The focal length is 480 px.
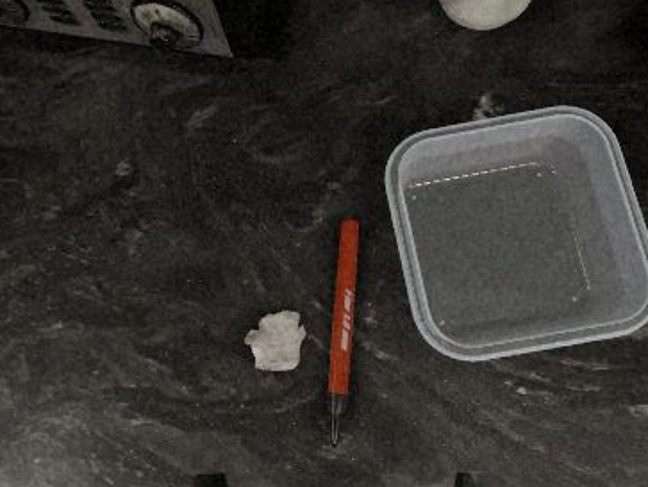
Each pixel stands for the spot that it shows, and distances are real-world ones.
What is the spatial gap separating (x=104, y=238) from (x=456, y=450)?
0.30 metres

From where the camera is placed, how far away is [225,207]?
1.218ft

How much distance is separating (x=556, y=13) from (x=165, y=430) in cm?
44.2

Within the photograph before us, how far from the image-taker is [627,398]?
1.081ft

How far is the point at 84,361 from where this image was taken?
1.140 feet

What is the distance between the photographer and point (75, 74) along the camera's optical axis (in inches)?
15.87

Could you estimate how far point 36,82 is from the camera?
1.321 ft

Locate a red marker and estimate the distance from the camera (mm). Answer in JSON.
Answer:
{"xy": [338, 409], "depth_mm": 322}

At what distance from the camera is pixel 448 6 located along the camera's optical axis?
38.4 centimetres

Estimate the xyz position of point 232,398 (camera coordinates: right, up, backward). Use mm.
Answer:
(-67, -111, -338)

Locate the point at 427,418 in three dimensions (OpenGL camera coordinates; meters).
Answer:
(0.070, -0.122, -0.330)

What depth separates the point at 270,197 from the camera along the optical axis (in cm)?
37.2

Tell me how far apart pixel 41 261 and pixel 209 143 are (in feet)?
0.52

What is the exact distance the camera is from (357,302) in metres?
0.35
